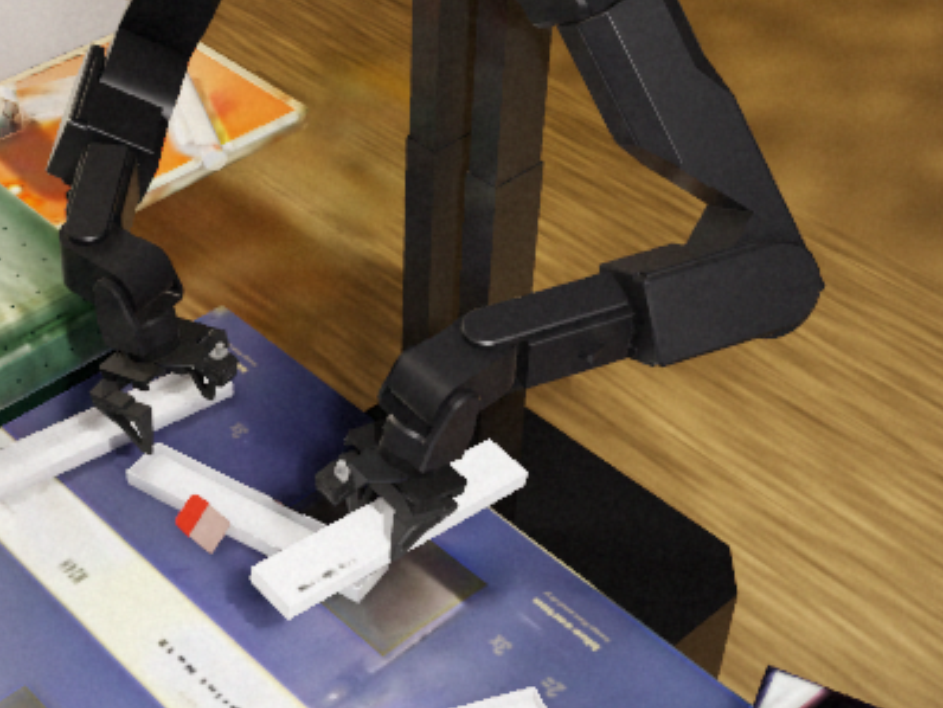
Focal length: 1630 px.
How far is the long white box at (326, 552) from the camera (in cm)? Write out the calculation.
Actual size ≈ 5.8 cm
Opposite edges: (316, 533), (345, 587)
Size in pixels = √((345 − 316)² + (587 − 533)²) = 61 px
Distance from the camera = focal length × actual size / size in pixels = 1630 × 5.8 / 61 = 155.0 cm
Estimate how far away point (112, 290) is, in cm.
155.5
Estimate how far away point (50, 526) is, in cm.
171.6
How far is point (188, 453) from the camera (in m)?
1.793
